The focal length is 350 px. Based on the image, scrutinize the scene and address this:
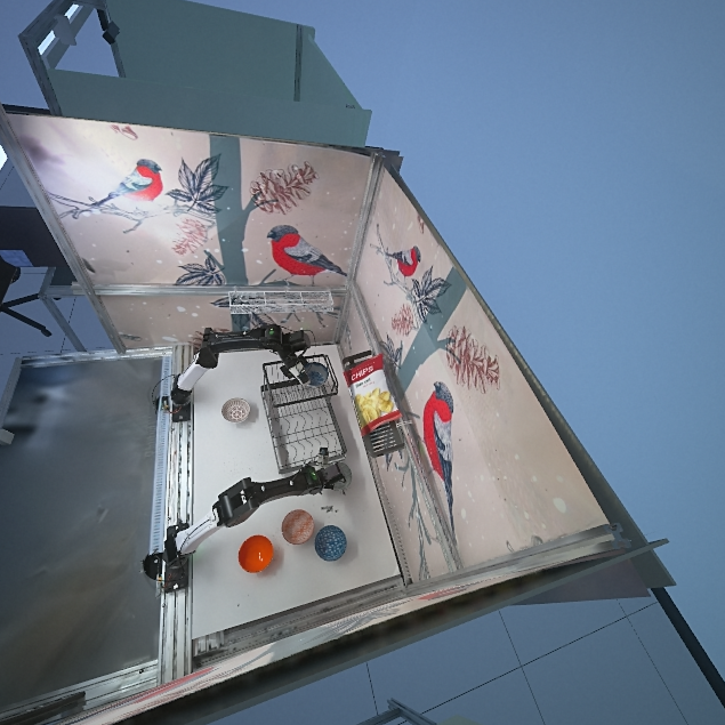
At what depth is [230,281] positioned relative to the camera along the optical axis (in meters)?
1.454

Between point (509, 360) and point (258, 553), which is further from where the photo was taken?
point (258, 553)

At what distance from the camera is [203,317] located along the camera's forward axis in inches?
61.91

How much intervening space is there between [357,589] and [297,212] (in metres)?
1.403

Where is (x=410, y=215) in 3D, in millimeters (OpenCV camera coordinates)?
(151, -464, 1083)

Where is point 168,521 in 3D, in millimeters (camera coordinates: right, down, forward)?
(-690, 562, 1231)

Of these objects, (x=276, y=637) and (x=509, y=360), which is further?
(x=276, y=637)

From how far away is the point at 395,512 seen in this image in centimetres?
140.9

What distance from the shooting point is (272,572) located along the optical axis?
1.197 m

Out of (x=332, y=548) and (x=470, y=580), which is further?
(x=332, y=548)

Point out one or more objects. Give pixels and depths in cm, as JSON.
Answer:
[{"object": "orange patterned bowl", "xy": [295, 526], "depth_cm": 128.8}, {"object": "white wire mesh basket", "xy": [296, 299], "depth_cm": 157.1}, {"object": "blue patterned bowl", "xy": [325, 540], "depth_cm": 128.0}, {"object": "black dish rack", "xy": [271, 397], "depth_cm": 129.7}]

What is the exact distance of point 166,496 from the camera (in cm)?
126.8

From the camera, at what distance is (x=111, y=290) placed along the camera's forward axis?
1.307 m

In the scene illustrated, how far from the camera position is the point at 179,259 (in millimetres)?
1317

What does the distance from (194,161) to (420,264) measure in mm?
770

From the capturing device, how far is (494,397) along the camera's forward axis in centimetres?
80.3

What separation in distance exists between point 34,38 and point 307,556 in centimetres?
187.5

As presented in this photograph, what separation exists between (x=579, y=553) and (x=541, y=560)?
9.8 cm
